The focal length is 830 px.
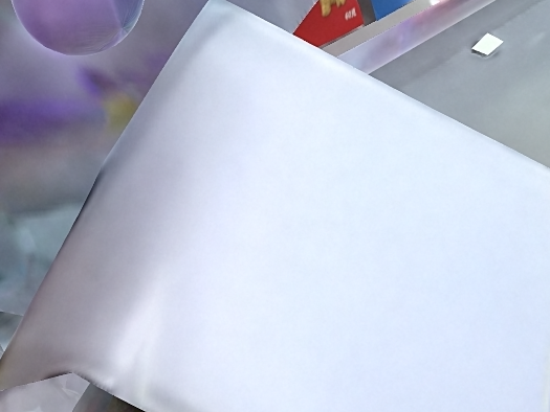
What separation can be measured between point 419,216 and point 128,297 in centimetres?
13.6

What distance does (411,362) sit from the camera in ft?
1.024

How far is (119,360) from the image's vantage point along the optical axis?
28.0 centimetres

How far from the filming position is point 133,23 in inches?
14.86

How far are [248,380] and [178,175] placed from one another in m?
0.106

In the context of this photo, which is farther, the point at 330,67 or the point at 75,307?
the point at 330,67

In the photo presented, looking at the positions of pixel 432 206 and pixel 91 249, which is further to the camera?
pixel 432 206

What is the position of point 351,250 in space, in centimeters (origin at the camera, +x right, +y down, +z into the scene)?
(3.0, 1.8, 33.7)

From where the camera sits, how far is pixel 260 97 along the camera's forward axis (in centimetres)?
38.4

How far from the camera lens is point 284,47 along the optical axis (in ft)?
1.343

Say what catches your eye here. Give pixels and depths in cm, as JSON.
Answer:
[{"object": "white card", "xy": [400, 326], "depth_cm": 32.1}]

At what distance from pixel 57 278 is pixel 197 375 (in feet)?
0.270

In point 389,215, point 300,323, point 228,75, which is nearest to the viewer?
point 300,323

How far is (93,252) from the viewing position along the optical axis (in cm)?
32.8

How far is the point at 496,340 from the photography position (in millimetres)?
342

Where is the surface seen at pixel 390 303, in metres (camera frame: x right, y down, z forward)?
(0.044, 0.038, 0.327)

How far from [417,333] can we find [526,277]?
7.9 centimetres

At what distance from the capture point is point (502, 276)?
0.370m
